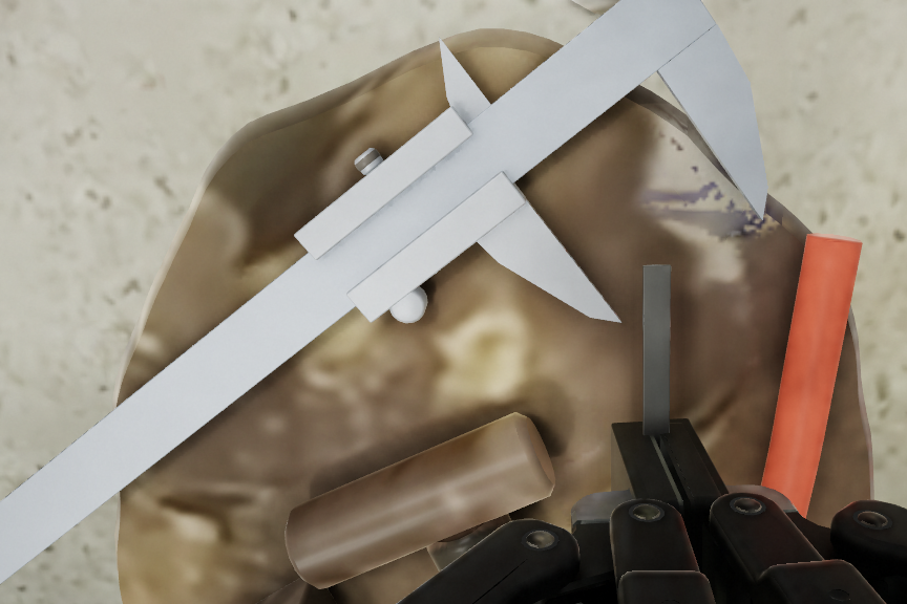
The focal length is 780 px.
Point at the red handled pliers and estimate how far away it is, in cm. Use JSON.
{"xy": [837, 263], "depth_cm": 16.9}
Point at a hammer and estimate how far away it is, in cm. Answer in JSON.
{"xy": [475, 482], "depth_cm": 17.3}
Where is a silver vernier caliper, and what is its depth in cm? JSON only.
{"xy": [477, 159], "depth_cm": 16.8}
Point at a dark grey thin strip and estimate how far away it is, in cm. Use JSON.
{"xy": [651, 326], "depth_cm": 15.9}
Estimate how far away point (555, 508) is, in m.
0.20
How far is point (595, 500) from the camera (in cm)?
14.4
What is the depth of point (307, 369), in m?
0.19
